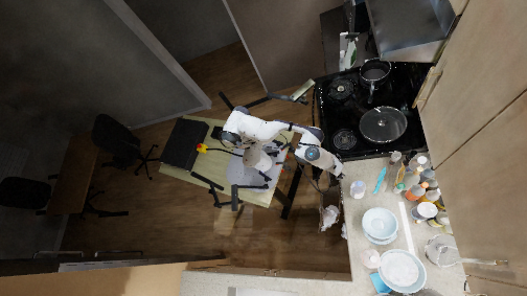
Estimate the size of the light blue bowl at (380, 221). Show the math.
Actual size ≈ 18.6 cm
Opposite edges: (380, 207), (380, 238)
Apparent size = 238 - 207 = 31 px
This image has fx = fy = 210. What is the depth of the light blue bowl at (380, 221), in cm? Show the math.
Distance from the camera = focal length * actual size / apparent size = 210 * 18.6 / 31 = 126.0 cm
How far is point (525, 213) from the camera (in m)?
0.426
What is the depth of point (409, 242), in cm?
121.1
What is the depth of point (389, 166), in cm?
137.1
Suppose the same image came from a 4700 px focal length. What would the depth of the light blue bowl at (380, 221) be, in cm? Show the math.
Distance from the camera = focal length * actual size / apparent size = 4700 * 18.6 / 31 = 2820.0 cm
